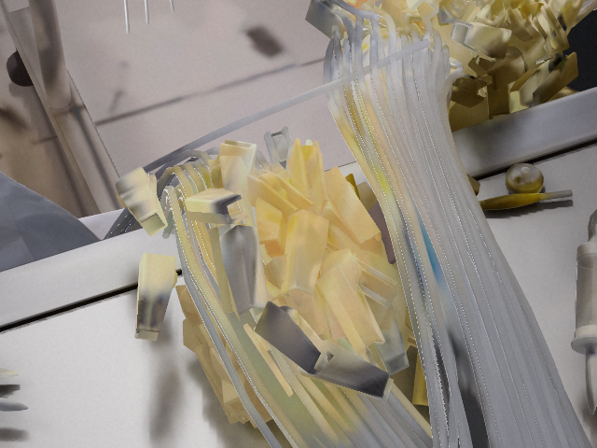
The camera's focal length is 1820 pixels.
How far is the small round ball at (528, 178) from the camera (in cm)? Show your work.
True size ≈ 1.7 cm
Edge pixels: (505, 178), (543, 178)
Apparent size = 543 - 505 = 38 px
Depth = focal length · true size / apparent size = 1820 · 1.7 / 38 = 81.4 cm
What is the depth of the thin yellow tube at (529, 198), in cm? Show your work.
True size ≈ 4.0 cm
Edge pixels: (485, 205), (572, 192)
Apparent size = √((572 - 485)² + (205 - 192)²) = 88 px
Depth = focal length · true size / apparent size = 1820 · 4.0 / 88 = 82.7 cm
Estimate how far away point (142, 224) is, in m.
0.76
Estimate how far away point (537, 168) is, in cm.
81.6
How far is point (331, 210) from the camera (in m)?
0.75
